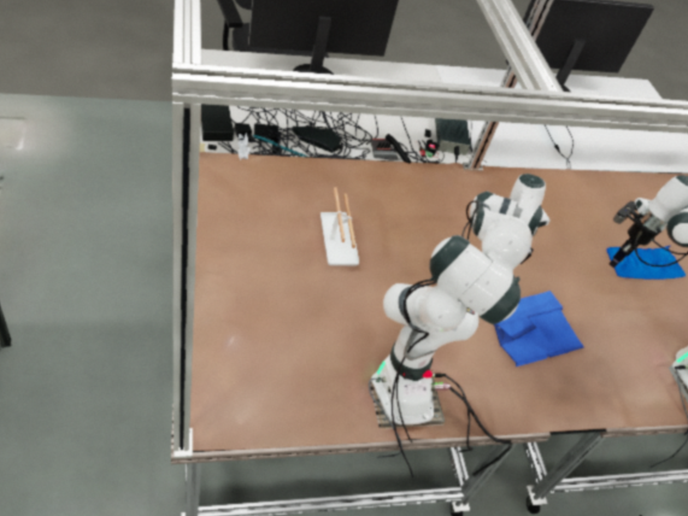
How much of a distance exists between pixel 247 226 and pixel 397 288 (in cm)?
77.6

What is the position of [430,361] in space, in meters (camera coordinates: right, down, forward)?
(0.248, 0.294, 1.937)

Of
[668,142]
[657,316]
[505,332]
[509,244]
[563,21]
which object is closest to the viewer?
[509,244]

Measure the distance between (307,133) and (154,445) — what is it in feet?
4.40

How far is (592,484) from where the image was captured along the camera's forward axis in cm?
258.7

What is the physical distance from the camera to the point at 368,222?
2.48m

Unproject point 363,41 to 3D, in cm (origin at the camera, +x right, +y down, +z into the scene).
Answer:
(8.3, -93.6, 293.1)

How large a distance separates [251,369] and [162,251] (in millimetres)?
1359

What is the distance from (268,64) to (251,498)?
182.7 cm

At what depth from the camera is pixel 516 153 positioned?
2.94 m

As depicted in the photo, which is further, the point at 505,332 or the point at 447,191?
the point at 447,191

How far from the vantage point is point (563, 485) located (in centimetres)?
257.5

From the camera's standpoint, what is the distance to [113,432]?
256.4 cm

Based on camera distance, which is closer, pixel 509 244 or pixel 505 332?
pixel 509 244

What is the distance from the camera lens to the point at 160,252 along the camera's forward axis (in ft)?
10.38

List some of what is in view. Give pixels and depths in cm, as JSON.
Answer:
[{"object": "white rack", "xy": [335, 239], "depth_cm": 238.9}, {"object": "blue folded fabric", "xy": [535, 317], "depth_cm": 230.9}]

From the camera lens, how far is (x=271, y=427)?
188.4 cm

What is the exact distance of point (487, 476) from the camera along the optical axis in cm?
233.6
